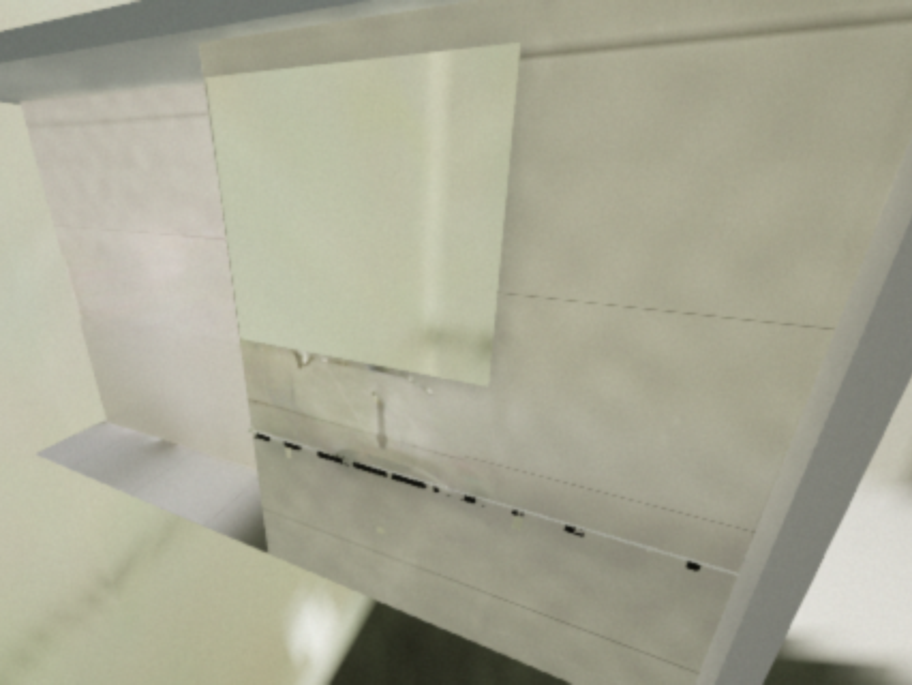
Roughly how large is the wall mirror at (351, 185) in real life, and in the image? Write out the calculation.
Real span: about 95.4 cm
Edge pixels: (336, 357), (363, 60)
Span in pixels = sqrt((363 - 336)^2 + (357 - 60)^2) = 298 px
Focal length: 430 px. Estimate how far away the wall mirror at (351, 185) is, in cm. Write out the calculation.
Distance = focal length * real span / span in pixels = 430 * 95.4 / 298 = 137.7 cm
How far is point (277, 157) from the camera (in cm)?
145.1
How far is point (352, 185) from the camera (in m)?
1.372
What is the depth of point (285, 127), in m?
1.402
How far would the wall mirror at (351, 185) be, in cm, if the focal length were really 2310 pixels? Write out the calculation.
Distance = focal length * real span / span in pixels = 2310 * 95.4 / 298 = 739.5 cm
